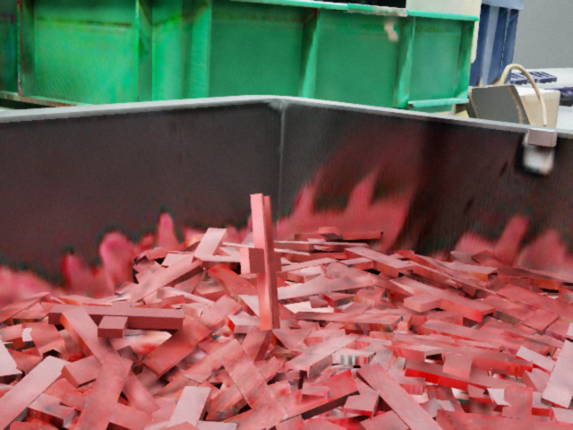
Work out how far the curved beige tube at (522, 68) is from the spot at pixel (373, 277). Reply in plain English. 67.6 centimeters
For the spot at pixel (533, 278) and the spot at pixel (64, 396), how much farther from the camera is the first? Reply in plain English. 9.5 centimeters farther.
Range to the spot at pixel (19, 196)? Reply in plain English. Looks like 30.0 centimeters.
